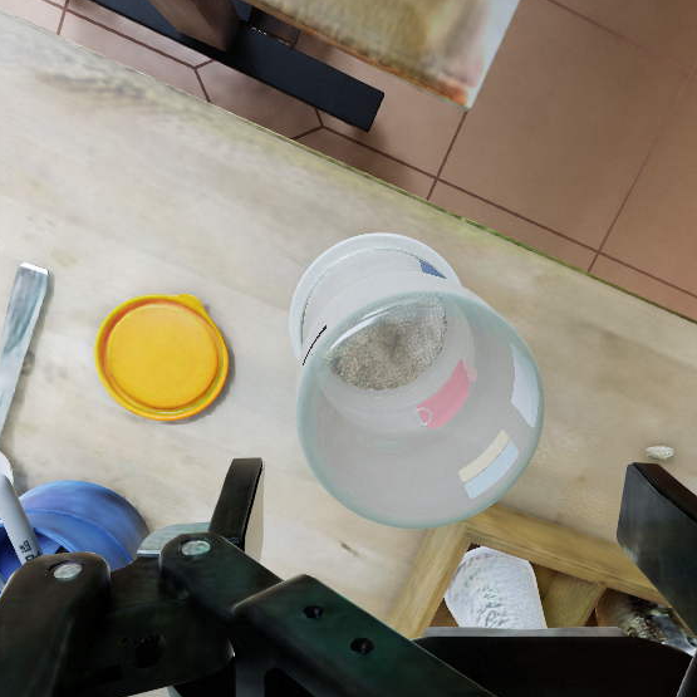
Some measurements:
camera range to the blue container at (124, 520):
407 mm
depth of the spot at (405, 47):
414 mm
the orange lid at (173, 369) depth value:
405 mm
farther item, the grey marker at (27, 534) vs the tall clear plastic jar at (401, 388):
The grey marker
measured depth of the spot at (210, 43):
1070 mm
